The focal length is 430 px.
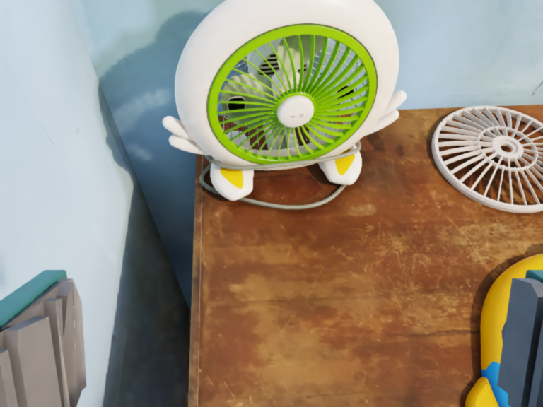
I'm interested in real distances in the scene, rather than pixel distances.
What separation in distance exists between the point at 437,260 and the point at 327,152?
0.18 m

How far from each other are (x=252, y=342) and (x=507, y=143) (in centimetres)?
43.5

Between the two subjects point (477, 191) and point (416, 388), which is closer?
point (416, 388)

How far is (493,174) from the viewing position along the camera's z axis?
0.56 meters

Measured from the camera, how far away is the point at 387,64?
0.45 meters

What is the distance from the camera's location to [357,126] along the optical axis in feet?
1.67

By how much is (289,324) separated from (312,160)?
19.6cm

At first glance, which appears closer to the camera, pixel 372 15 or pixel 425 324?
pixel 372 15

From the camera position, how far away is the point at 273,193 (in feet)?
1.84

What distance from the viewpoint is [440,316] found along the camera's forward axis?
18.39 inches

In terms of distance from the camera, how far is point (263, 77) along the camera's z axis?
1.594ft

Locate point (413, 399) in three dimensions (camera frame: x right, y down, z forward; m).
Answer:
(0.138, 0.191, 0.419)

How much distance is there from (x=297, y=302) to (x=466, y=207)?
0.836 feet

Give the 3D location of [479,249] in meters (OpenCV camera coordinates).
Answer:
(0.248, 0.055, 0.515)

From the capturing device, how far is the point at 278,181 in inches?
22.50

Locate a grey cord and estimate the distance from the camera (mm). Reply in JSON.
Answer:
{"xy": [332, 158], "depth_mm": 532}

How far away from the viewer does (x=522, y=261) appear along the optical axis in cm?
49.0
